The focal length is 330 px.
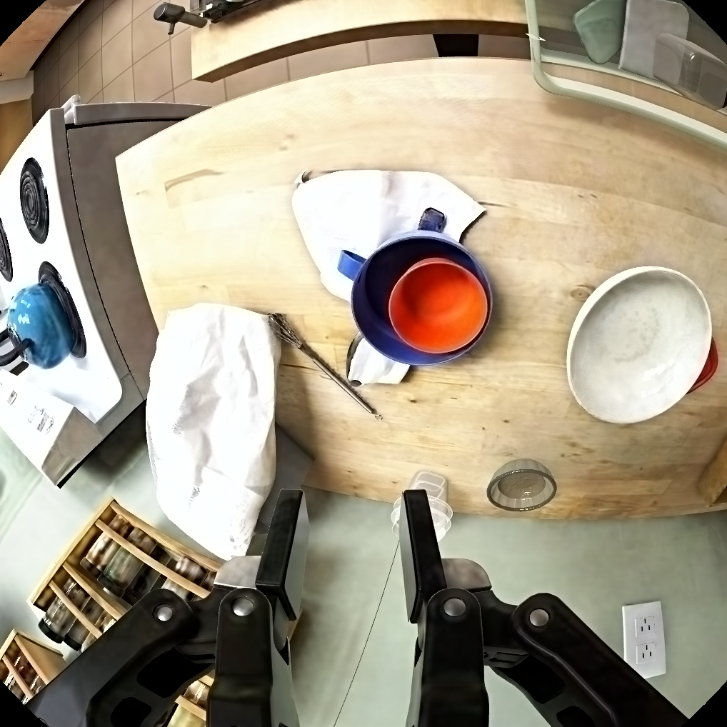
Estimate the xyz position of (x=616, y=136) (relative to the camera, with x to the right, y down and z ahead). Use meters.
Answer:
(0.198, -0.177, 0.162)

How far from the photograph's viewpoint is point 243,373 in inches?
12.89

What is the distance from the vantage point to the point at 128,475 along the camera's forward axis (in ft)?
1.816

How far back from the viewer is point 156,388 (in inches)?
12.46

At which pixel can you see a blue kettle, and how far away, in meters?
[53, 344], 0.458 meters

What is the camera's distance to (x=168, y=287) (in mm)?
376

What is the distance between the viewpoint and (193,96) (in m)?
0.973

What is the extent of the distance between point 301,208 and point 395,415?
0.243 metres

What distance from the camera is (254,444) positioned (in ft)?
1.103

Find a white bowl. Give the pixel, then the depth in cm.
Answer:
[664, 355], 22.2 cm

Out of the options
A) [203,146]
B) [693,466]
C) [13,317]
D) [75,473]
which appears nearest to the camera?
[203,146]

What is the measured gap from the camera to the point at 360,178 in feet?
0.794

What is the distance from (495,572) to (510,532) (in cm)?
7.0

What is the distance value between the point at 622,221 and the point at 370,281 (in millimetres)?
228

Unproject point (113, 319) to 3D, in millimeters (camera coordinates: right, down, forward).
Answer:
(-489, -86, 520)

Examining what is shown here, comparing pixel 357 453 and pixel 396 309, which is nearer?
pixel 396 309

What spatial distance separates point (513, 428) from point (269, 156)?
0.374 meters

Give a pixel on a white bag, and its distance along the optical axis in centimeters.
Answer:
(231, 433), 33.5 centimeters

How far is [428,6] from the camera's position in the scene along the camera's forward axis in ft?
0.574

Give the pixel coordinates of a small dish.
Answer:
[533, 489]

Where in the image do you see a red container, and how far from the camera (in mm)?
[430,318], 286 mm

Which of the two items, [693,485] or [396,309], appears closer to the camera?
[396,309]
